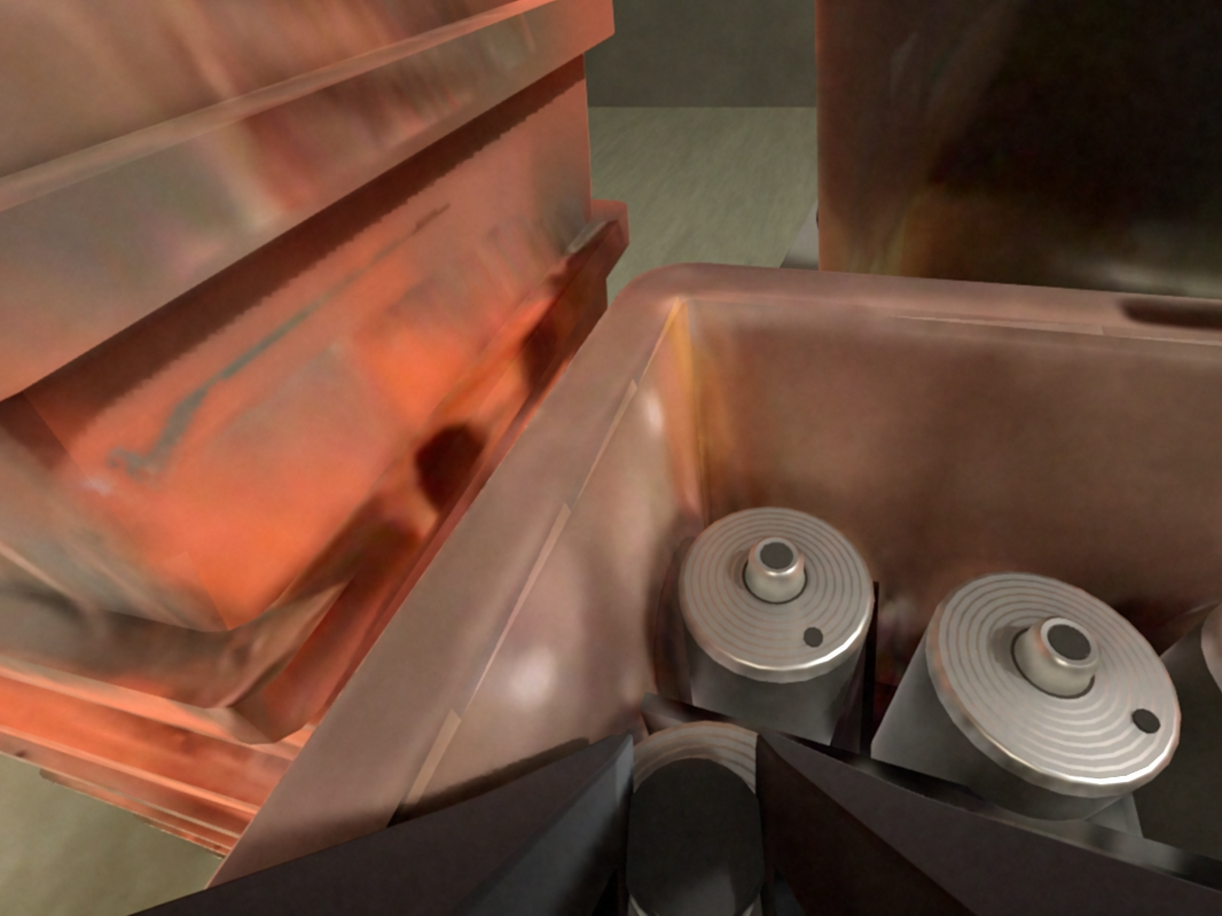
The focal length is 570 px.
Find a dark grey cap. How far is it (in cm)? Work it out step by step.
Position in the image: (707, 823)
Opposite edges: (628, 836), (762, 836)
Span in pixels = 762 − 628 = 134 px
Real span ≈ 1.5 cm
Depth = focal length × real span / span in pixels = 570 × 1.5 / 134 = 6.4 cm
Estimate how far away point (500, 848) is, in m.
0.028
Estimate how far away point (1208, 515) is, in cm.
9.7
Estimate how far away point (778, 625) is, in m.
0.092
